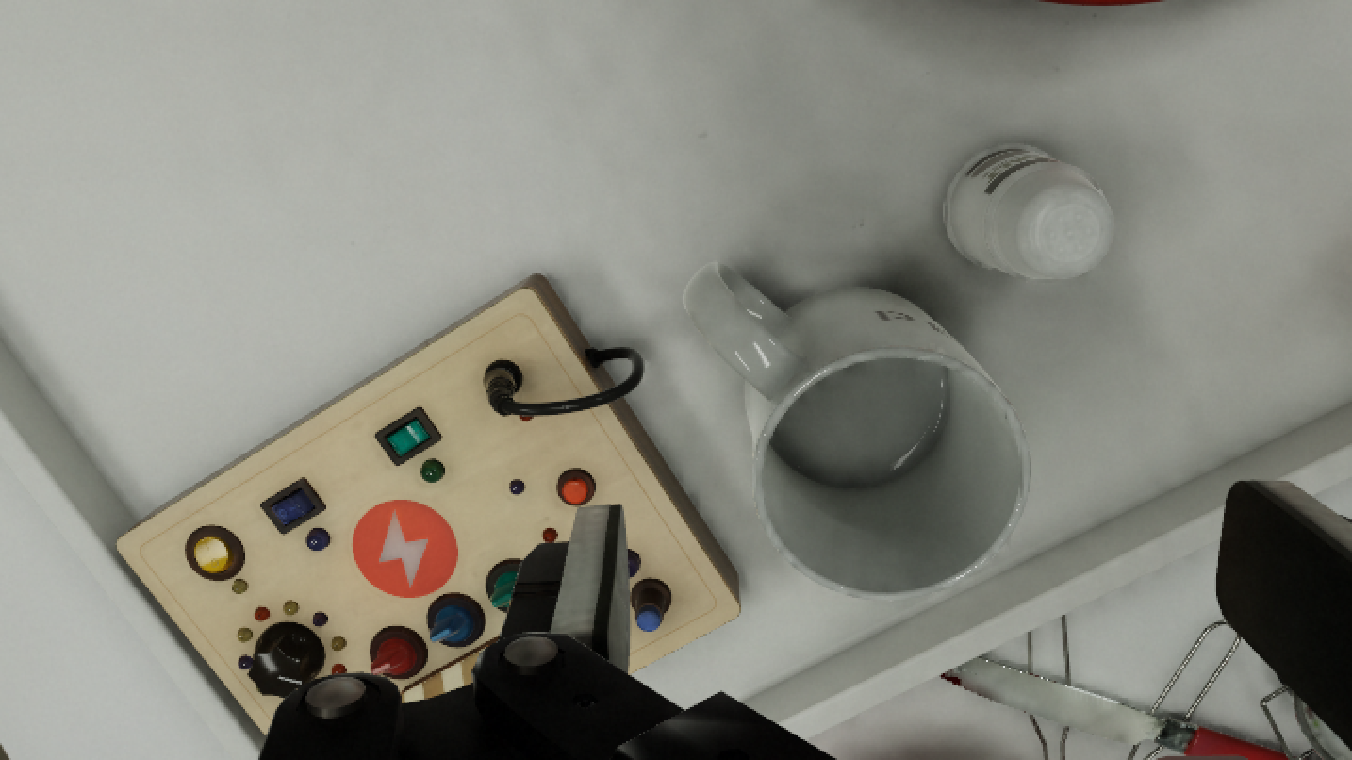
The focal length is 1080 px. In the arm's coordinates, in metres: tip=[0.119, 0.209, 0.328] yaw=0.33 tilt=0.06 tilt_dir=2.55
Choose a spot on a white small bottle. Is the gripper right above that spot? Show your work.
White small bottle: at (1007, 215)
Going straight down, the gripper lands at: (788, 267)
Offset right in the picture ≈ 0.063 m
Offset up in the picture ≈ 0.024 m
Picture right, in the arm's axes = (cos(yaw), sin(yaw)) = (cos(0.33), sin(0.33)) = (0.946, 0.324)
Picture up, in the arm's axes = (-sin(yaw), cos(yaw)) = (-0.324, 0.946)
Move = offset right × picture right + offset up × picture up = 0.063 × (0.946, 0.324) + 0.024 × (-0.324, 0.946) = (0.052, 0.043) m
New position = tip + move = (0.119, 0.209) + (0.052, 0.043) = (0.171, 0.252) m
Distance to move = √(0.052² + 0.043²) = 0.067 m
Lined up (within 0.02 m)? 0.067 ≥ 0.02, so no
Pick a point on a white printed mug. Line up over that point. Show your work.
White printed mug: at (864, 415)
Going straight down, the gripper lands at: (788, 267)
Offset right in the picture ≈ 0.027 m
Offset up in the picture ≈ -0.057 m
Picture right, in the arm's axes = (cos(yaw), sin(yaw)) = (cos(0.33), sin(0.33)) = (0.946, 0.324)
Picture up, in the arm's axes = (-sin(yaw), cos(yaw)) = (-0.324, 0.946)
Move = offset right × picture right + offset up × picture up = 0.027 × (0.946, 0.324) + (-0.057) × (-0.324, 0.946) = (0.044, -0.045) m
New position = tip + move = (0.119, 0.209) + (0.044, -0.045) = (0.163, 0.164) m
Distance to move = √(0.044² + (-0.045)²) = 0.063 m
Lined up before moving (within 0.02 m)? 0.063 ≥ 0.02, so no
